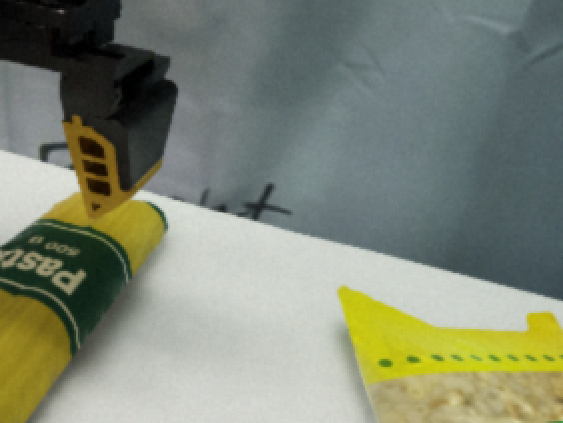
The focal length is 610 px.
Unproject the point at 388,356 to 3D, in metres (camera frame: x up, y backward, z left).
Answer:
(-0.072, -0.302, -0.053)

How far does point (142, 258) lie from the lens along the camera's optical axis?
38.7 cm

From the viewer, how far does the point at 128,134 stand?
234 millimetres

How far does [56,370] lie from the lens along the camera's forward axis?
0.950 ft

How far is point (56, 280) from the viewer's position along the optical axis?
32.6 cm

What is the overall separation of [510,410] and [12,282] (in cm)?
25.1

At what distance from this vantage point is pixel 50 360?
288 mm

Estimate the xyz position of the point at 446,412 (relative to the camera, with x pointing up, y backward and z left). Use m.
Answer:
(-0.085, -0.258, -0.070)

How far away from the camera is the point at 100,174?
0.254m

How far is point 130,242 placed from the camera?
1.252 feet

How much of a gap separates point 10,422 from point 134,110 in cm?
14.2

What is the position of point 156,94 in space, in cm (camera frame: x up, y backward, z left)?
(5.0, -26.2, 5.4)

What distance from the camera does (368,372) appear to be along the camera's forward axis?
0.305 metres

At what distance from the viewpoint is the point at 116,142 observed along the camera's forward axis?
0.237 m

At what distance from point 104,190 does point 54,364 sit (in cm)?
9.1
